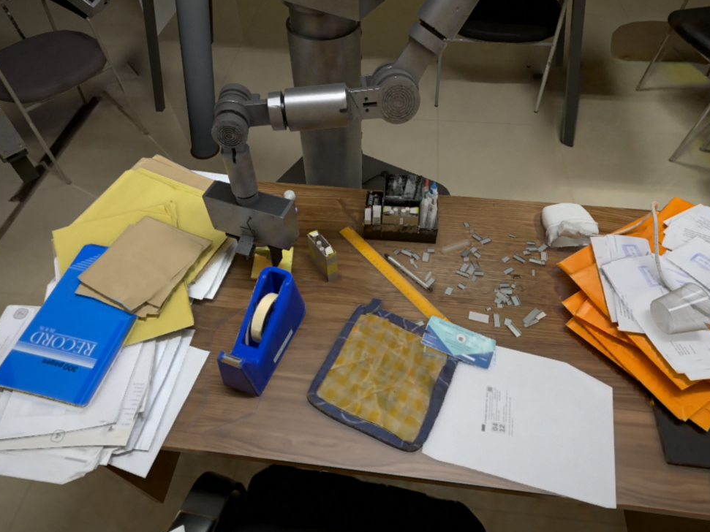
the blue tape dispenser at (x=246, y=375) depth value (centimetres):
73
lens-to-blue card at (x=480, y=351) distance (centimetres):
83
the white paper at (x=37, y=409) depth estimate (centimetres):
75
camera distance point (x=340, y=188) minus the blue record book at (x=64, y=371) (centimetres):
31
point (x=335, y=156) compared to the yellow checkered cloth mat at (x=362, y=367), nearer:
yellow checkered cloth mat at (x=362, y=367)
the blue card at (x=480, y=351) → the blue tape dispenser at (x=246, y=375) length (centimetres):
39
